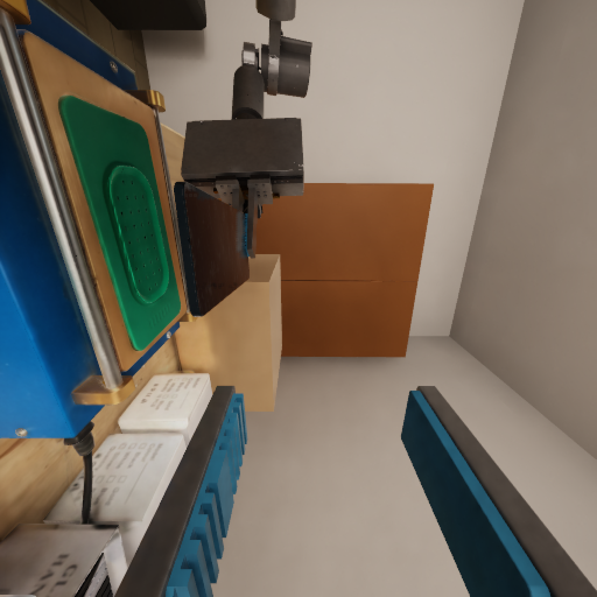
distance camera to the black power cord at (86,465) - 22.2 cm
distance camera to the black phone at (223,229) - 19.6 cm
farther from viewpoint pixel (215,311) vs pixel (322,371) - pixel (322,371)
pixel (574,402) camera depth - 132.9 cm
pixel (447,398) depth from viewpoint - 163.2 cm
